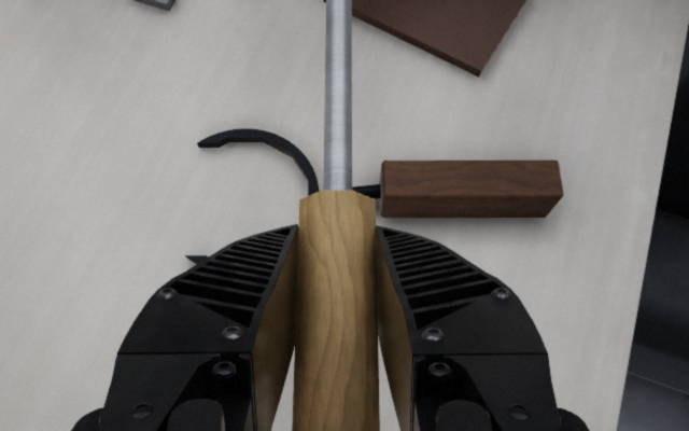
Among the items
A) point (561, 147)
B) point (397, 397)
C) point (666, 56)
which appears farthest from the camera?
point (666, 56)

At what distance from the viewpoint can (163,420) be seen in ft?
0.263

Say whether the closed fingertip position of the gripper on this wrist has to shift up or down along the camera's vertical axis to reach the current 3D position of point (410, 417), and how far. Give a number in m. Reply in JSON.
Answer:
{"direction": "down", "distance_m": 0.019}

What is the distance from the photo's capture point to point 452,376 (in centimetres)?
9.5

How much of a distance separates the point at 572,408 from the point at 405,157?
0.458 ft

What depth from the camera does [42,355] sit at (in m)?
0.264

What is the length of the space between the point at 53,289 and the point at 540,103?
0.261 meters

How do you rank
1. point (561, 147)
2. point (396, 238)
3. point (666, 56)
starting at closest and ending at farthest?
point (396, 238)
point (561, 147)
point (666, 56)

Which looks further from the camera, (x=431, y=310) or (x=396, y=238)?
(x=396, y=238)

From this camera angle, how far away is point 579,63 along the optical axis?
1.061ft

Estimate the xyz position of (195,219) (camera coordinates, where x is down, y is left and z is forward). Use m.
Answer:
(0.002, 0.073, 0.289)

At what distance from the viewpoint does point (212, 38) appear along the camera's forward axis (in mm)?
331

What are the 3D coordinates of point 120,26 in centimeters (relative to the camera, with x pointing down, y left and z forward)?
(-10.7, 12.7, 33.4)

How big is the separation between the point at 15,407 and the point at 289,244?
0.189 metres

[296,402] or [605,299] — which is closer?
[296,402]

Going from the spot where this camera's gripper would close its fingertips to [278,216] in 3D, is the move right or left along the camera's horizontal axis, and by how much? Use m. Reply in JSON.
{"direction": "left", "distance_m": 0.031}

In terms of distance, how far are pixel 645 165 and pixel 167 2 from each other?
10.69 inches

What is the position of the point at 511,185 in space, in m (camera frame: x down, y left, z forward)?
(-0.013, -0.076, 0.266)

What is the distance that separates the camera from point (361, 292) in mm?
142

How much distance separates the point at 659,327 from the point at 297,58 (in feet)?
1.754

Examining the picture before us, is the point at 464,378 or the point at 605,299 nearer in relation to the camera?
the point at 464,378

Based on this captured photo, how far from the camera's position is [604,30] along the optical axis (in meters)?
0.332

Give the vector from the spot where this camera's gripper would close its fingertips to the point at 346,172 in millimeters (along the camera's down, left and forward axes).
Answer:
(-27, -2, 2)

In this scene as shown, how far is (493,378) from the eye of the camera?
3.51 inches

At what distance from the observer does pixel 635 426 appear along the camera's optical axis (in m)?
0.829

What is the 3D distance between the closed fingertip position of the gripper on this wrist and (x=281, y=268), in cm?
3.3

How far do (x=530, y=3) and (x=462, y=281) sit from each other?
10.52 inches
